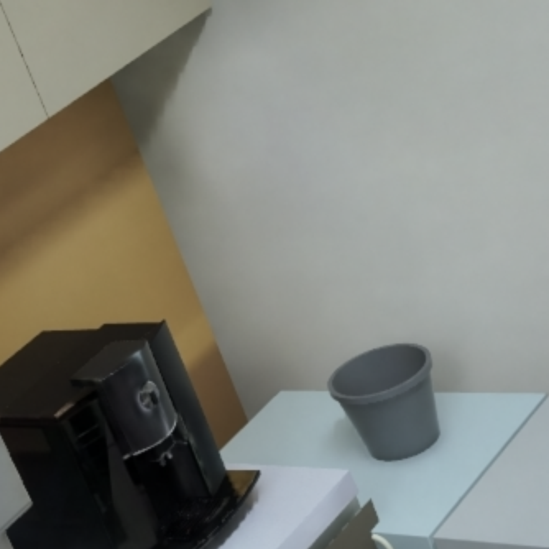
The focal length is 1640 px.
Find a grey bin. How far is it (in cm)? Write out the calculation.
Pixel: (393, 375)
Edge pixels: (372, 350), (408, 458)
Size in pixels = sqrt((408 - 372)^2 + (458 - 350)^2) = 114 px
True size ≈ 21.5 cm
Depth = focal length * true size / size in pixels = 1640 * 21.5 / 114 = 309.3 cm
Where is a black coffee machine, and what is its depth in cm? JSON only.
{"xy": [117, 441], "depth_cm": 250.9}
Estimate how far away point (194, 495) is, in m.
2.677
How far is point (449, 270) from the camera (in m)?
2.893
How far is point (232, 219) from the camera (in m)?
3.169
